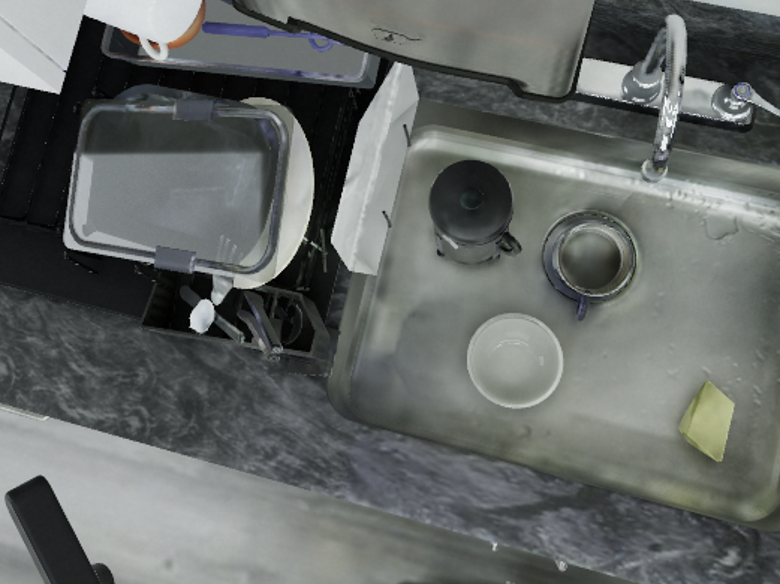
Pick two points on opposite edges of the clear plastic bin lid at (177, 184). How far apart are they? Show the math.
Physical size ≈ 17.8 cm
Edges: (167, 269), (188, 99)
Apparent size = √((188 − 167)² + (269 − 99)²) = 171 px
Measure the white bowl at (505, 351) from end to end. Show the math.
Physical size ≈ 11.5 cm
Edges: (515, 312), (515, 408)
Apparent size = 408 − 312 = 96 px
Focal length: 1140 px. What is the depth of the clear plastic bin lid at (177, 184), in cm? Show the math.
Depth = focal length × physical size ÷ apparent size = 1140 × 17.8 ÷ 171 = 118.7 cm
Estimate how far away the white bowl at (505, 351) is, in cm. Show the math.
Depth = focal length × physical size ÷ apparent size = 1140 × 11.5 ÷ 96 = 136.6 cm
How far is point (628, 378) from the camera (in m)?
1.405
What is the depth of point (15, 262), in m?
1.410
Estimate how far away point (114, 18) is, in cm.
123.1
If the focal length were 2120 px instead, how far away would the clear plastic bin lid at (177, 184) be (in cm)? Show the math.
Depth = focal length × physical size ÷ apparent size = 2120 × 17.8 ÷ 171 = 220.7 cm
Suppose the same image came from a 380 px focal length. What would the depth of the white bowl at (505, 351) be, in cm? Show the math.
Depth = focal length × physical size ÷ apparent size = 380 × 11.5 ÷ 96 = 45.5 cm
